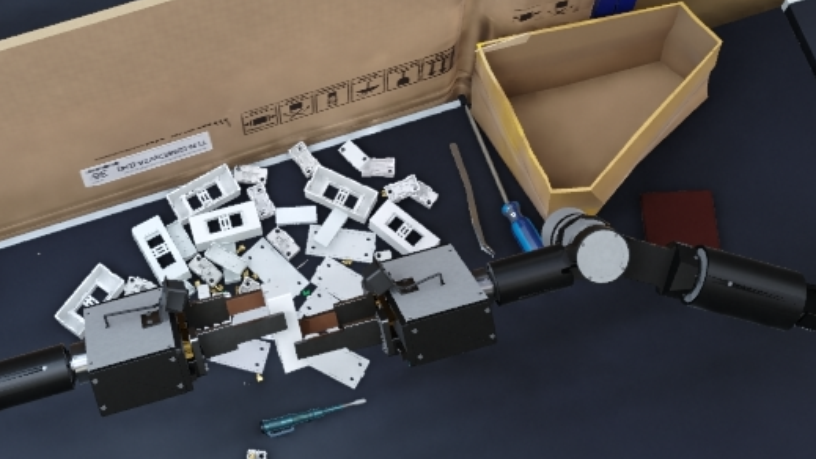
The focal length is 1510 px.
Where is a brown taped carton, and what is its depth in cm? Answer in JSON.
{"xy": [571, 101], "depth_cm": 179.3}
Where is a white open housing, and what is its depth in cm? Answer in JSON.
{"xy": [198, 186], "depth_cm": 175.6}
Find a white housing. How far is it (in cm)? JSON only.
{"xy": [283, 301], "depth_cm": 136.2}
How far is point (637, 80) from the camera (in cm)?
180.6
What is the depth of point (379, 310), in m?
1.38
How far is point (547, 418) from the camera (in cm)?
167.1
